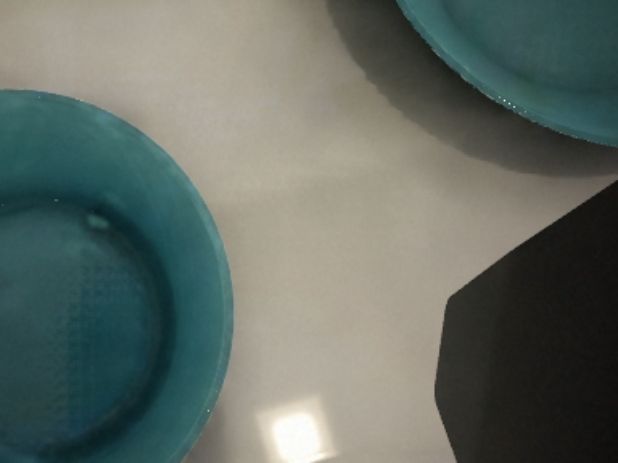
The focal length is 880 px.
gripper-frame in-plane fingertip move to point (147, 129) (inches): 0.7 left; 1.6 down
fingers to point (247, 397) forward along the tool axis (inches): 4.9
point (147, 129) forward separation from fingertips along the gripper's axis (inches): 6.7
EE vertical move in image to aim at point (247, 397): down
